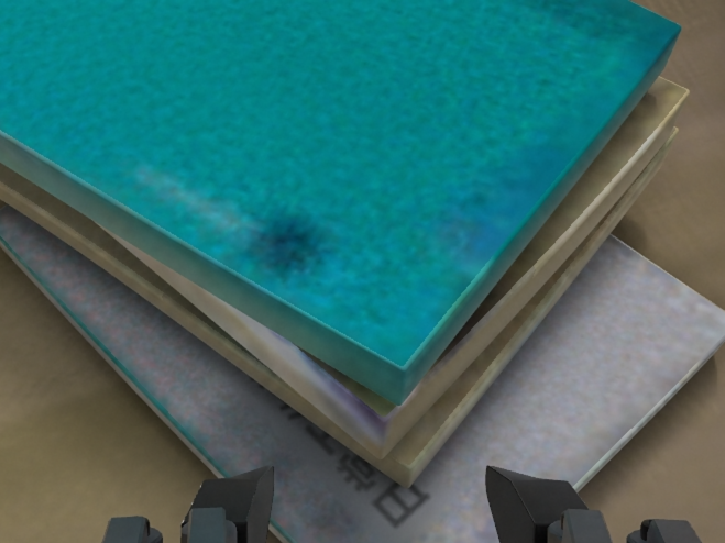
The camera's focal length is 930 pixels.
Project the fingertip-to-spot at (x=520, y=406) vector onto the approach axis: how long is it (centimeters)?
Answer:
About 4.2 cm, forward only.
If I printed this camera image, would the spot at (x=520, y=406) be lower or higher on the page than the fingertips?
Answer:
In the camera image, the spot at (x=520, y=406) appears higher than the fingertips.
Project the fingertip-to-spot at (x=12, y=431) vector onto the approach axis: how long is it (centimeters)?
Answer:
About 6.0 cm, forward only.
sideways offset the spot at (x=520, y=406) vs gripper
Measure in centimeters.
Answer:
I'd say 4.2 cm to the right.
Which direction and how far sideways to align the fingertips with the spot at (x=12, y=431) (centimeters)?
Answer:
For the spot at (x=12, y=431): 11.5 cm to the left.
